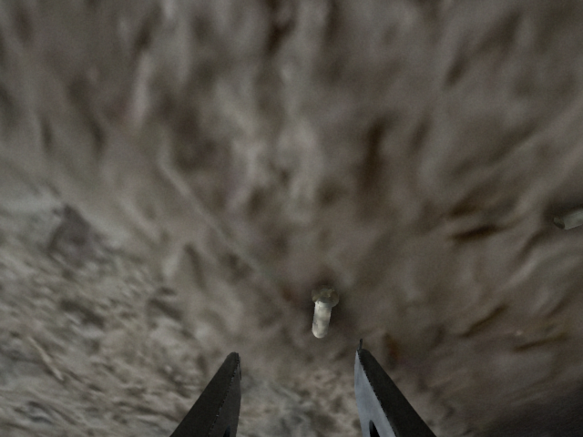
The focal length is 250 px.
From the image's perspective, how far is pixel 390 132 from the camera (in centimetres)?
7.4

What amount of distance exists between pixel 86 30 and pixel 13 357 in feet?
0.527

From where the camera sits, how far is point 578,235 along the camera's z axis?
89mm

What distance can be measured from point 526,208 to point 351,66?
2.94 inches

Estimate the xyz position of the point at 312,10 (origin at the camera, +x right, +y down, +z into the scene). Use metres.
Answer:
(0.006, -0.054, 0.066)

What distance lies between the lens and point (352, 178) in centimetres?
7.9

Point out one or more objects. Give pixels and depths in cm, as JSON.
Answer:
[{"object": "small metal fastener", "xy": [329, 297], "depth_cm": 9.0}]

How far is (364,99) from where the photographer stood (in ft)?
0.233

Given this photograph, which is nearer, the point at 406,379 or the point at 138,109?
the point at 138,109

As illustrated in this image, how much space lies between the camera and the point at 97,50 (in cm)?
7.2

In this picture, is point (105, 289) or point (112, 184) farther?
point (105, 289)

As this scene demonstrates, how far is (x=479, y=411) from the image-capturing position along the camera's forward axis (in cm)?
12.9

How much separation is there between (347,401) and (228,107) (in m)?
0.151

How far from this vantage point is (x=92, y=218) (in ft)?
0.303

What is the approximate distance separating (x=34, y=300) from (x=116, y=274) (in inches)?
1.80

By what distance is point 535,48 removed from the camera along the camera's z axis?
6.8cm

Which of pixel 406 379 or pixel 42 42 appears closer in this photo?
pixel 42 42

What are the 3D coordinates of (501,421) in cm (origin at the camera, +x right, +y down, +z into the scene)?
(11.1, 10.7, 13.3)
